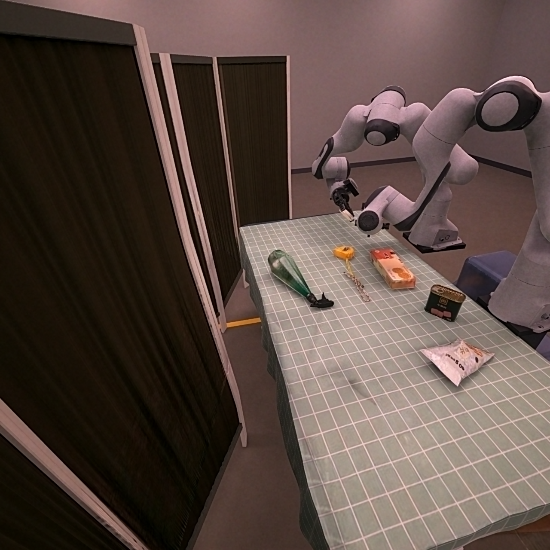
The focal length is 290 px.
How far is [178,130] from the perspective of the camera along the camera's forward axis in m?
1.295

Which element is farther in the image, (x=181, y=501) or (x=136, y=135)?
(x=181, y=501)

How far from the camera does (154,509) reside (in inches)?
28.86

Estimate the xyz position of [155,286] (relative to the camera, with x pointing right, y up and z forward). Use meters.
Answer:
(-0.265, -0.025, 0.654)

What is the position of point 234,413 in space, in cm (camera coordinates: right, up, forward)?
(-16.1, -55.0, 116.9)

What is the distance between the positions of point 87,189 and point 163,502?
31.14 inches

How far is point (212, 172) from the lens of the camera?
5.423ft

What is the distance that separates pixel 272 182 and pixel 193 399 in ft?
5.320

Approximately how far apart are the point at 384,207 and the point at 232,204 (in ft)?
3.933

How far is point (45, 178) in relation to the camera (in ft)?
1.306

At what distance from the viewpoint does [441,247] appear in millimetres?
1278

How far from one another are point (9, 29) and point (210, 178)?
1.330 metres

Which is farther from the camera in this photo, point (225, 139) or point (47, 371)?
point (225, 139)

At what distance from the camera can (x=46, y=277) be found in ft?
1.352

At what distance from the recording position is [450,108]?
29.81 inches

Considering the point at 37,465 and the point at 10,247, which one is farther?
the point at 37,465

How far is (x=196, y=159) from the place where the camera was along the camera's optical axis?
4.832 feet
